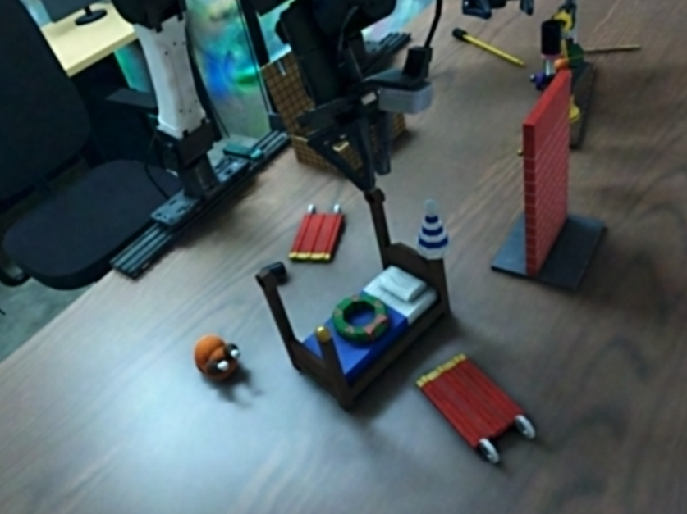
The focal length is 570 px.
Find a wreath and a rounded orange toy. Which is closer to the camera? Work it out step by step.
Wreath: at (364, 333), depth: about 64.0 cm
Rounded orange toy: at (209, 355), depth: about 70.4 cm
Comparison: 64.0 < 70.4
Closer to the camera: wreath
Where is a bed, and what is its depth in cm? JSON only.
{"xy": [419, 291], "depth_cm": 68.3}
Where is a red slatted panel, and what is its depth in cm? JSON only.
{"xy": [467, 411], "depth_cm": 58.3}
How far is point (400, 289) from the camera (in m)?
0.68
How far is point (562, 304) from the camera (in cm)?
67.1
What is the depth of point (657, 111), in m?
0.92
